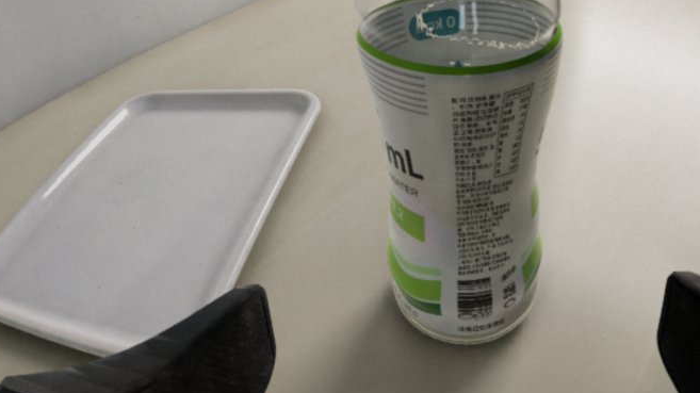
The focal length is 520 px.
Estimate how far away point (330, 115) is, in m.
0.402
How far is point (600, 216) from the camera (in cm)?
29.0
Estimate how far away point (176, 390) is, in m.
0.074
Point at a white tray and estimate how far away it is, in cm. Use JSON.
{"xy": [191, 168], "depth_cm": 34.3}
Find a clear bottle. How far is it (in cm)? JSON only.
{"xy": [443, 1], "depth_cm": 13.7}
